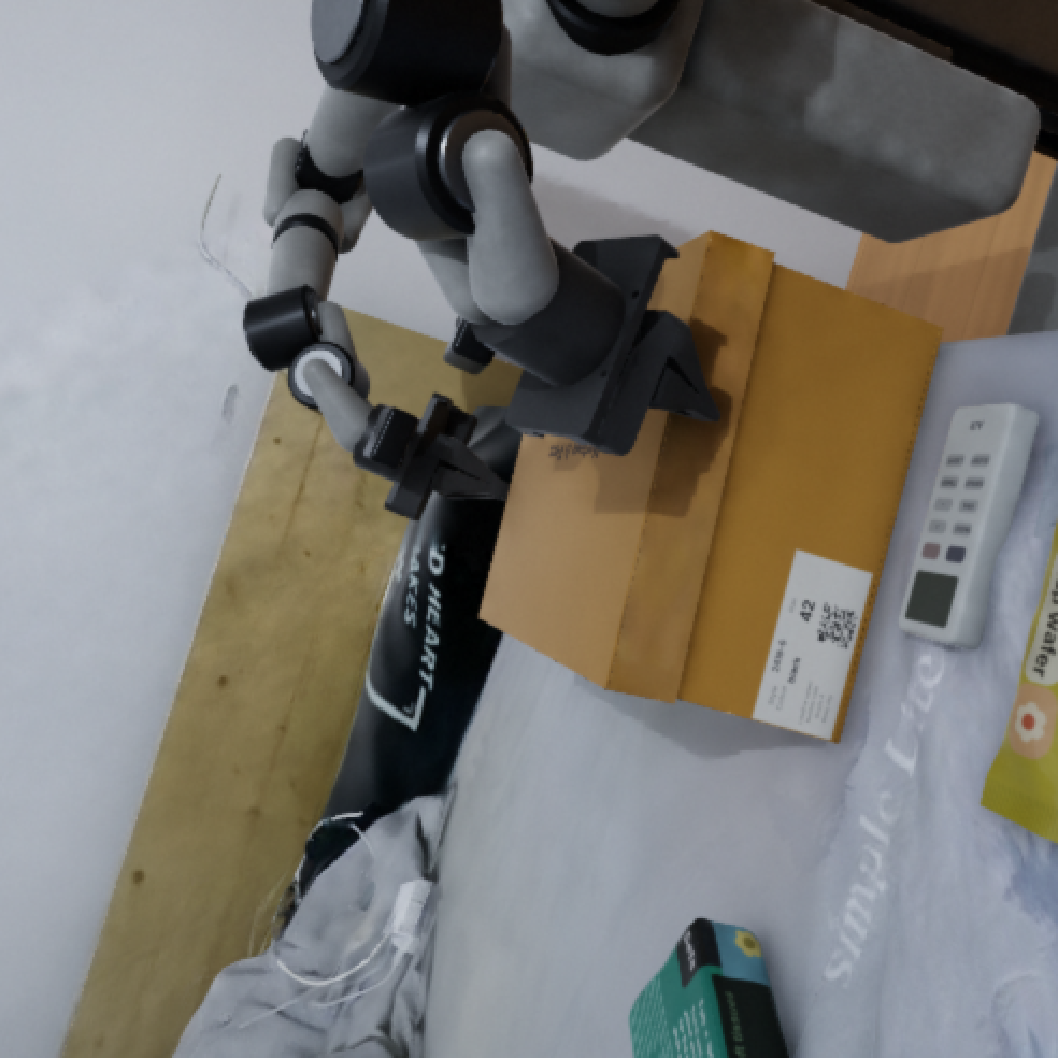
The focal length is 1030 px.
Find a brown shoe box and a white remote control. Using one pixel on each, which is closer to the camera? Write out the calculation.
Brown shoe box: at (839, 495), depth ≈ 57.7 cm
White remote control: at (988, 433), depth ≈ 50.3 cm
Depths: 50.3 < 57.7
Closer: white remote control
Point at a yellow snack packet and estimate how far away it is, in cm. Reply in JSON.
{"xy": [1039, 790], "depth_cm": 41.2}
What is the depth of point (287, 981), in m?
1.391
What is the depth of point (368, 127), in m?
0.984
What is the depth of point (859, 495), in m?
0.579
